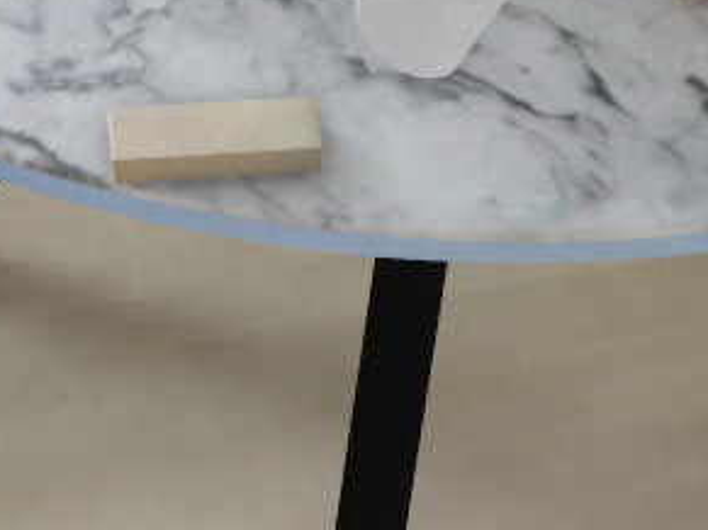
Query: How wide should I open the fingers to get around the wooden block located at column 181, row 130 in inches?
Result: Approx. 1.1 inches.
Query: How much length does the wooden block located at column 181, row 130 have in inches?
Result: Approx. 3.0 inches.
